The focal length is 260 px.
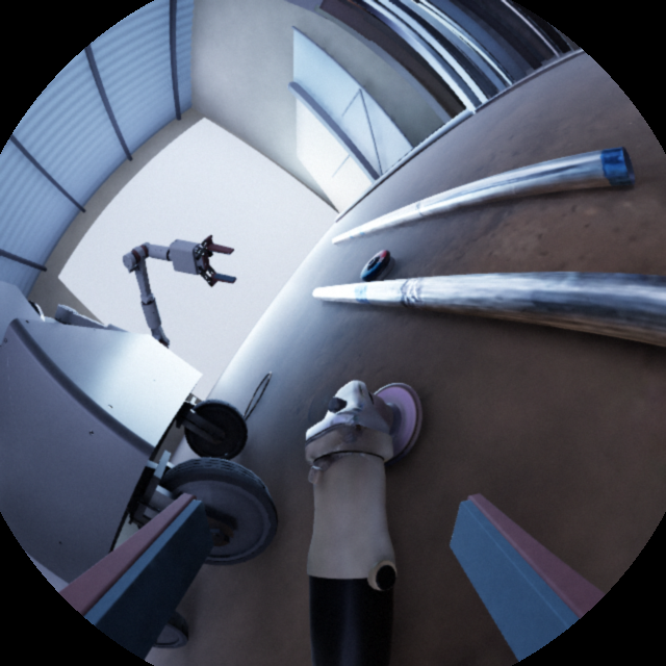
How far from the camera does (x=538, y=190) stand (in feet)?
0.801

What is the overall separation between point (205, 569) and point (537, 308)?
2.289 feet

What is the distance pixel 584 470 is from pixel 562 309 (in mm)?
111

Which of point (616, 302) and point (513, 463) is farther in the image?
point (513, 463)

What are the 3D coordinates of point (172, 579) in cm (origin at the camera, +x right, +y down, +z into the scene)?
(-3.8, 5.9, 3.3)

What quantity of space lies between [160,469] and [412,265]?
52.4 cm

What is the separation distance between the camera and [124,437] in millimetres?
153

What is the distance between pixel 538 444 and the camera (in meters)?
0.129

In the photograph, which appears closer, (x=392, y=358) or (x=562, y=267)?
(x=562, y=267)

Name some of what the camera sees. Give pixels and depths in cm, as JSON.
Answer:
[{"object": "steel pipe", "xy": [542, 293], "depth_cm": 15.0}, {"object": "angle grinder", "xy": [341, 502], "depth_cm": 15.4}]

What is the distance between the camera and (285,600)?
0.590 feet

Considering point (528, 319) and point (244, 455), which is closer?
point (528, 319)

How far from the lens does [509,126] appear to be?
483 millimetres

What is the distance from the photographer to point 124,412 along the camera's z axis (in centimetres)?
17.8

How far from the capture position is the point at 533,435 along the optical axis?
13.6 centimetres

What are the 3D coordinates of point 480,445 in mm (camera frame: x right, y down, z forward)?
(116, 89, 169)

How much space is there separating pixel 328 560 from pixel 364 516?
1.57 inches

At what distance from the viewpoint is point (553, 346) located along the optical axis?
16.0 cm
